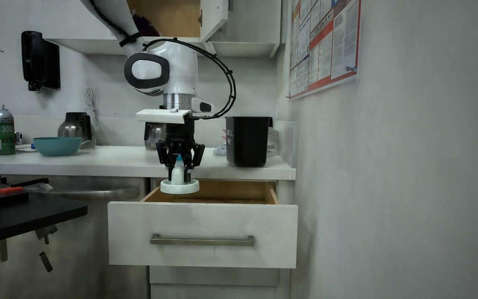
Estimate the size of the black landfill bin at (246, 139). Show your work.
Actual span ≈ 16.4 cm
Opposite edges: (248, 116), (248, 167)
Span in the image = 167 − 116 = 51 px
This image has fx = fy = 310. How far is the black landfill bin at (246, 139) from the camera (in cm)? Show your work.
Distance from the camera = focal length × actual span ÷ span in the image = 310 × 16.4 ÷ 51 = 99.7 cm
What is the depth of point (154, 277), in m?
1.075
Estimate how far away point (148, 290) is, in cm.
110.2
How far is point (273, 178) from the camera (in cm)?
101.7
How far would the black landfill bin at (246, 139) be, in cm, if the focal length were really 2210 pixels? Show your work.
Distance from the camera = focal length × actual span ÷ span in the image = 2210 × 16.4 ÷ 51 = 710.7 cm
